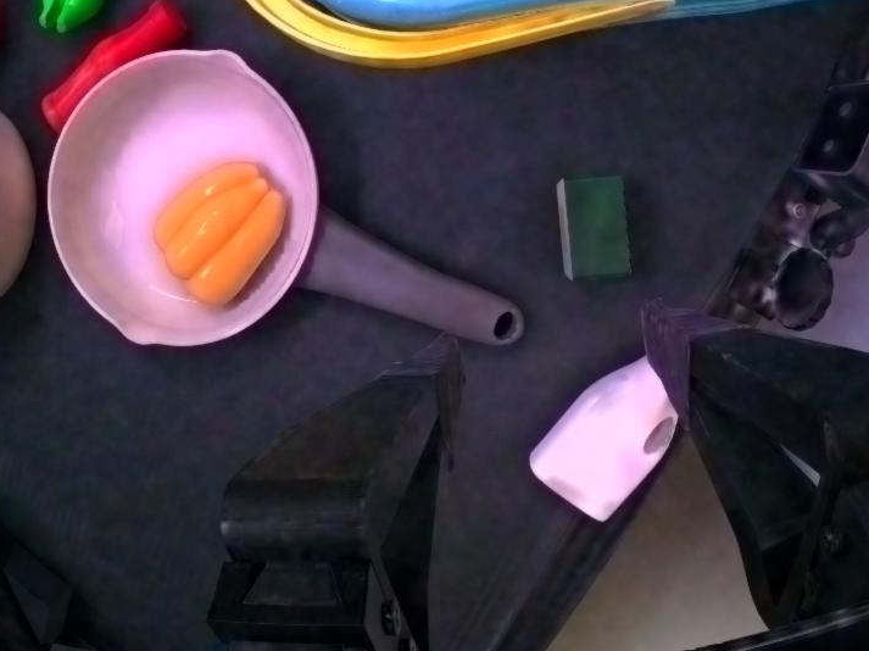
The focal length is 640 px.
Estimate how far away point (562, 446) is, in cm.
24.0
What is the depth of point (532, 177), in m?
0.263
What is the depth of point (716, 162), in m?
0.264
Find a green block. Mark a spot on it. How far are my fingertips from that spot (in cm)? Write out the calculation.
Where the fingertips would meet: at (548, 328), depth: about 15.3 cm
Green block: at (584, 205), depth: about 22.6 cm
Ahead = object depth - fingertip depth = 22.6 - 15.3 = 7.3 cm
Right of the fingertips: about 1.6 cm
Down from the fingertips: about -3.3 cm
Distance = sqrt(ahead^2 + right^2 + down^2) = sqrt(7.3^2 + 1.6^2 + (-3.3)^2) = 8.2 cm
